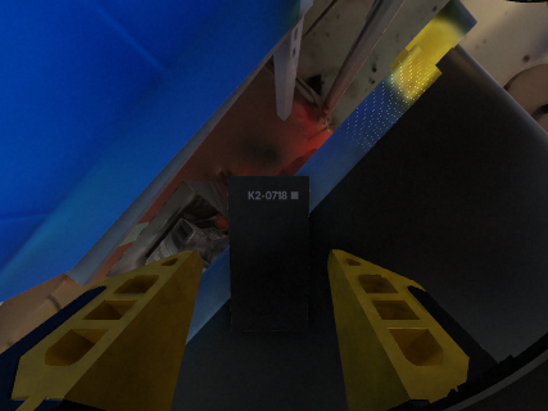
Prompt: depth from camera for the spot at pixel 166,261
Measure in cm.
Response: 9.1 cm

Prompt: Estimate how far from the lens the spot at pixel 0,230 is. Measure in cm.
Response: 18.6 cm

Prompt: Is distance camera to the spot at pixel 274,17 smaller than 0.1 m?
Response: no

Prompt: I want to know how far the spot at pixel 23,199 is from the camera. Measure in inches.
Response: 7.1 in

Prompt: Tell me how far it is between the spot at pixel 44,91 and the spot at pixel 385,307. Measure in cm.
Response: 21.7 cm

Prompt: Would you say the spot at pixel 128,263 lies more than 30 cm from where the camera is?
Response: yes

